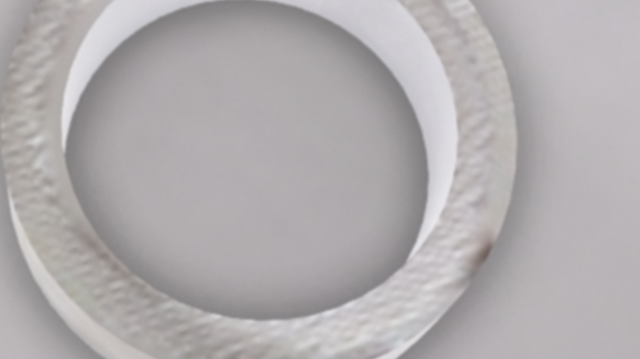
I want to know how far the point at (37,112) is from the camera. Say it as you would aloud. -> sixteen centimetres
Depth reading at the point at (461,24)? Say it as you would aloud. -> seventeen centimetres
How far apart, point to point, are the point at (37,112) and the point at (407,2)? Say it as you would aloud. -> four centimetres
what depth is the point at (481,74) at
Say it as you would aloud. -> sixteen centimetres
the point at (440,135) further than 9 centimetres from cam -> yep
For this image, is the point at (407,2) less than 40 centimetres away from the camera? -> yep
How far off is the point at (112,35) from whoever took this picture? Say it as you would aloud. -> seventeen centimetres
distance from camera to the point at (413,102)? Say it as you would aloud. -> eighteen centimetres
